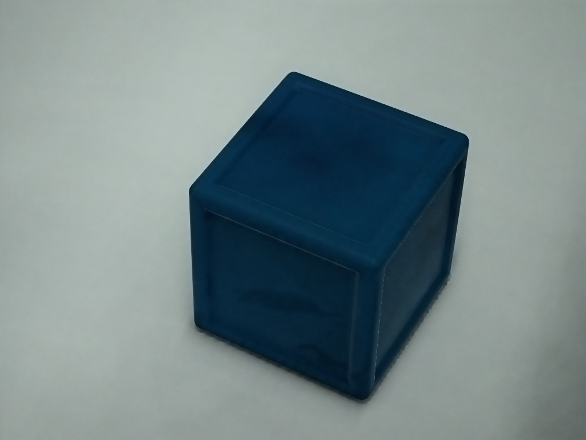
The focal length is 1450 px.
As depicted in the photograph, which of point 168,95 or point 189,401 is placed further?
point 168,95

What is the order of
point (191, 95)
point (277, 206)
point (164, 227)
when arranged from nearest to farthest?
point (277, 206), point (164, 227), point (191, 95)

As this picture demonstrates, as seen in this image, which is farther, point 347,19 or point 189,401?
point 347,19

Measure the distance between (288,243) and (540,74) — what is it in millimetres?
159

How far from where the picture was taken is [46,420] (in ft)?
1.249

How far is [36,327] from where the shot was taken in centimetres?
40.3

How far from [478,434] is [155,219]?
118 mm

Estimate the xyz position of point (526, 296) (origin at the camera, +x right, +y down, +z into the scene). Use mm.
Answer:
(66, 22, 414)

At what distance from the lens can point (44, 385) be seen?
38.9 cm

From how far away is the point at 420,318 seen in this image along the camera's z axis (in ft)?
1.328

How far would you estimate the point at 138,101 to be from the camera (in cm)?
47.0

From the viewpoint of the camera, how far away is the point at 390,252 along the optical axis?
352 mm

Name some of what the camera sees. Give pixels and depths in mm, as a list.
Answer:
- dark blue block (295, 238): 355 mm

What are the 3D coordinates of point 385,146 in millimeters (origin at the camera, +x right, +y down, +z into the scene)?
(24, -19, 378)

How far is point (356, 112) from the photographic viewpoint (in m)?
0.387

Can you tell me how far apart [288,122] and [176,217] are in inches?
2.55

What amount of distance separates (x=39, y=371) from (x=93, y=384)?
0.61 inches

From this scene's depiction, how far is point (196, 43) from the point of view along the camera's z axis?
491 mm
